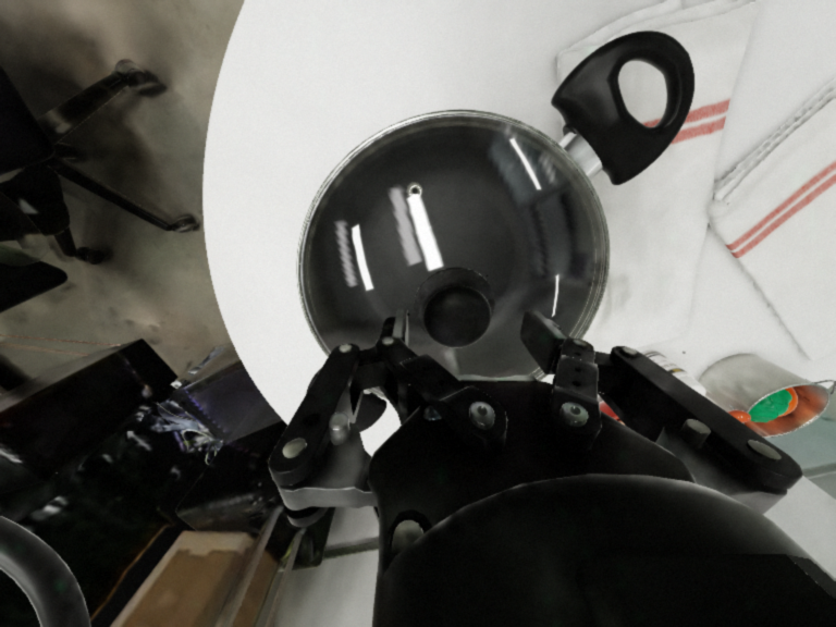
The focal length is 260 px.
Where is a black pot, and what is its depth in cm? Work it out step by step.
Location: (623, 152)
Opposite edges: (587, 56), (666, 147)
Apparent size = √((666 - 587)² + (147 - 56)²) = 121 px
True size ≈ 7.7 cm
Depth = focal length × true size / apparent size = 260 × 7.7 / 121 = 16.5 cm
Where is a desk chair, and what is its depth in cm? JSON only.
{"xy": [31, 205], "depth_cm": 68.7}
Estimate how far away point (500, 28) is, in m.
0.221
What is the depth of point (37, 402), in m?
0.835
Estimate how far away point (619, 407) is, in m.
0.107
